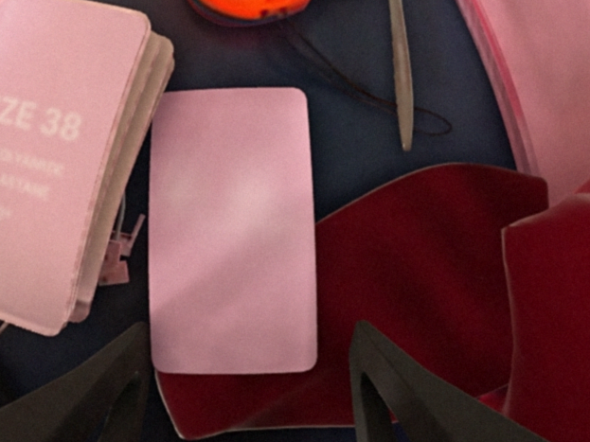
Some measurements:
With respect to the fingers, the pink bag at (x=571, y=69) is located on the right.
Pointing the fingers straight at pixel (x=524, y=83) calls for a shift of 10.6 cm to the right and 7.2 cm up.
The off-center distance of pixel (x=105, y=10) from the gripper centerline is 3.8 cm to the left.
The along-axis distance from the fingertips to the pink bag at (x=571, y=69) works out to 6.6 cm.
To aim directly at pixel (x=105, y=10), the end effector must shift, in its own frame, up.
